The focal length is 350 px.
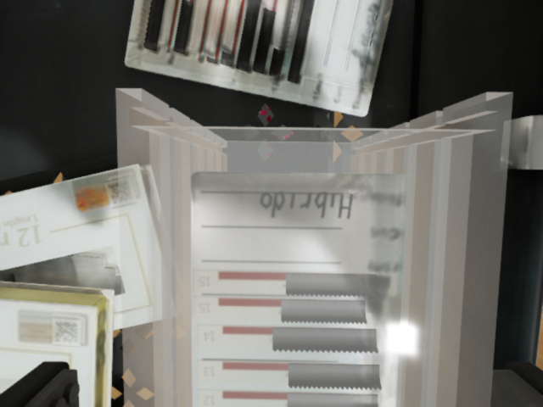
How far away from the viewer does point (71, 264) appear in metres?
0.146

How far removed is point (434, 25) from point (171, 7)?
0.099 meters

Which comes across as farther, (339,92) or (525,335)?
(339,92)

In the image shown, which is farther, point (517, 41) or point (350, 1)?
point (350, 1)

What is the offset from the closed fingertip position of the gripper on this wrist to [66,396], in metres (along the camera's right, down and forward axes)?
(-0.036, -0.006, -0.016)

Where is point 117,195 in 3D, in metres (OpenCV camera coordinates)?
(-0.057, -0.003, 0.132)

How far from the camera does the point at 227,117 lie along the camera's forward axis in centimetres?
14.3

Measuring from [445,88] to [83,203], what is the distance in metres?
0.135

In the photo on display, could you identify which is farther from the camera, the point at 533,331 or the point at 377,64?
the point at 377,64

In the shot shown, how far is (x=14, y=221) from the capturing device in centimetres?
13.3

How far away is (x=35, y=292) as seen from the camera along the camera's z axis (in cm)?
13.1

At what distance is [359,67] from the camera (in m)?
0.139

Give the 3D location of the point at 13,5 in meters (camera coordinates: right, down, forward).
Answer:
(-0.102, -0.078, 0.140)

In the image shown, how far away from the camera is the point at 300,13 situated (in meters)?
0.137

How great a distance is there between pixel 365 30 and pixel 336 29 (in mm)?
11

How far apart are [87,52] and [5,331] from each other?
4.24 inches

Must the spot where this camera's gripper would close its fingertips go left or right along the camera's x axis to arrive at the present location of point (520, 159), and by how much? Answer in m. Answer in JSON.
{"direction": "right", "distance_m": 0.053}

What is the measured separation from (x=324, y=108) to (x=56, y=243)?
0.115m

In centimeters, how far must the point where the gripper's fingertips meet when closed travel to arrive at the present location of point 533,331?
5.9

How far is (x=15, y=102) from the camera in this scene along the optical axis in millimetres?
143

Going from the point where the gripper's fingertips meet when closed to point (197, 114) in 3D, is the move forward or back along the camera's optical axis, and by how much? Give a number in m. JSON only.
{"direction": "forward", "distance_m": 0.069}

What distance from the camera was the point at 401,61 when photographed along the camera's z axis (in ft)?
0.459

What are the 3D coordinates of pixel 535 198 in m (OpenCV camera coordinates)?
(0.060, -0.001, 0.081)

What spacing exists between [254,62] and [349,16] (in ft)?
0.133

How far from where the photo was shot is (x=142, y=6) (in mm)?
137
